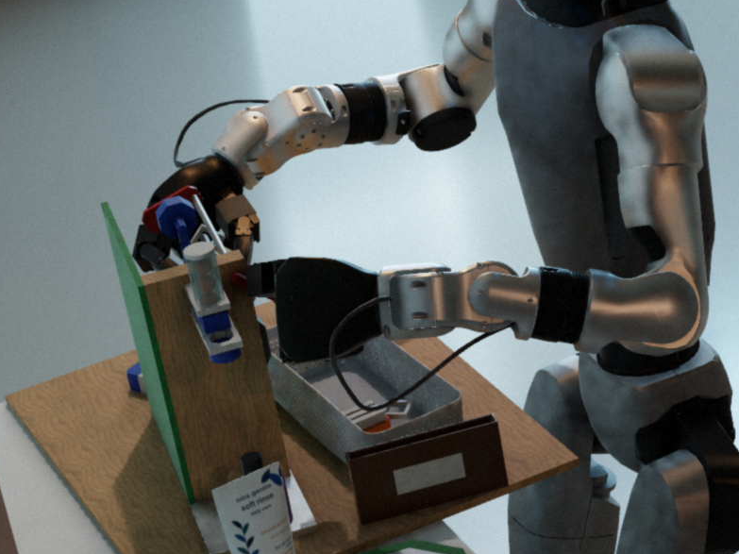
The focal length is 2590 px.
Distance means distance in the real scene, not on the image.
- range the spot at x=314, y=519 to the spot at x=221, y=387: 0.14 m.
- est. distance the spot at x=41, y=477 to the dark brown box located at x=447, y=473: 0.41 m.
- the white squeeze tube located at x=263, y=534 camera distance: 2.01 m.
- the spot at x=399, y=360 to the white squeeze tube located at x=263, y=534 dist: 0.37 m.
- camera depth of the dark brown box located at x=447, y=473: 2.18 m.
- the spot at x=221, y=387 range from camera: 2.21 m.
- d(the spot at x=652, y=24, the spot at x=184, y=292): 0.45 m.
